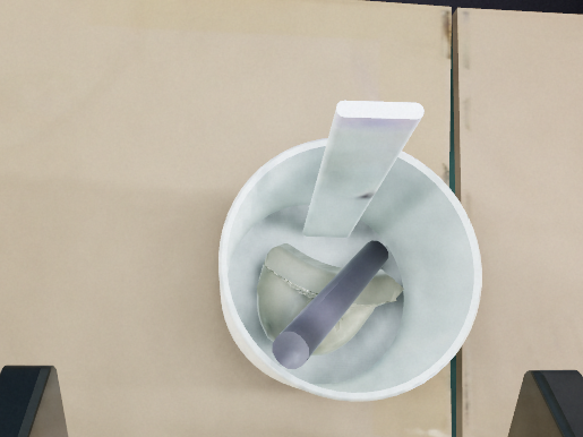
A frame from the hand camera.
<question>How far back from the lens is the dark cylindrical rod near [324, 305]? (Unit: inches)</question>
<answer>9.3 in from the camera.</answer>
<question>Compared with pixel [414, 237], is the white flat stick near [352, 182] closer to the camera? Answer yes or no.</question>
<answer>Yes.</answer>
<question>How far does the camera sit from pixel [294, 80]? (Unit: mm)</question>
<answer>328 mm or so.</answer>
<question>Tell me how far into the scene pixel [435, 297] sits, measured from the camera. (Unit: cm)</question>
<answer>Its depth is about 26.3 cm.</answer>
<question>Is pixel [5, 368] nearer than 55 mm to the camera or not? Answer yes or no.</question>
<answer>No.</answer>
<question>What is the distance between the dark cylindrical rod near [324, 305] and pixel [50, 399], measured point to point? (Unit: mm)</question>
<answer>Roughly 150 mm.</answer>
